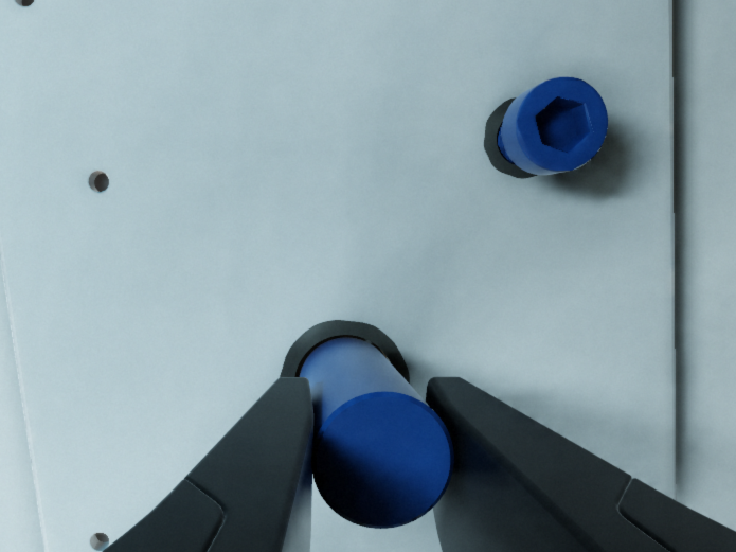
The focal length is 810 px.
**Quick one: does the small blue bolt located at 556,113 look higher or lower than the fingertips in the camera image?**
higher

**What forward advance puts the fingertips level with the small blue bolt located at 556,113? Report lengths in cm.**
2.5 cm

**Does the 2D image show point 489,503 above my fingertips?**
no

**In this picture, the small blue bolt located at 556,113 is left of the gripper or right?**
right

